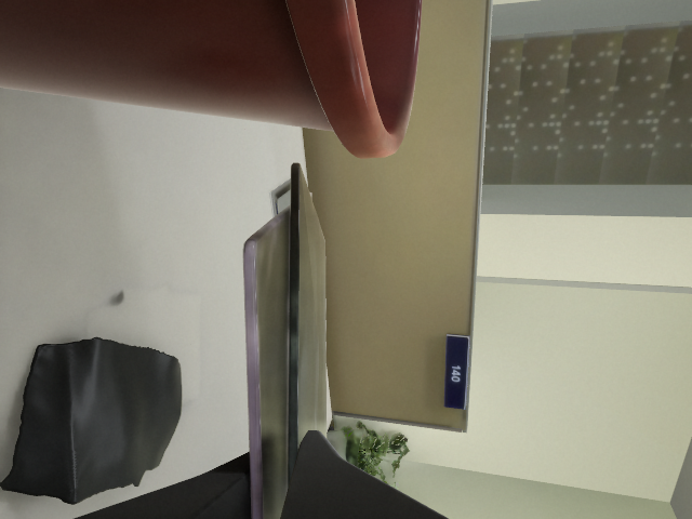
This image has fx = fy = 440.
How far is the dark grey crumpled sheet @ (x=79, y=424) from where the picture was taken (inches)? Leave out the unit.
14.4

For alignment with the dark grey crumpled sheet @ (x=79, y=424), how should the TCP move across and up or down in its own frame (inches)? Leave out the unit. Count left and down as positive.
(+8.1, +4.8)

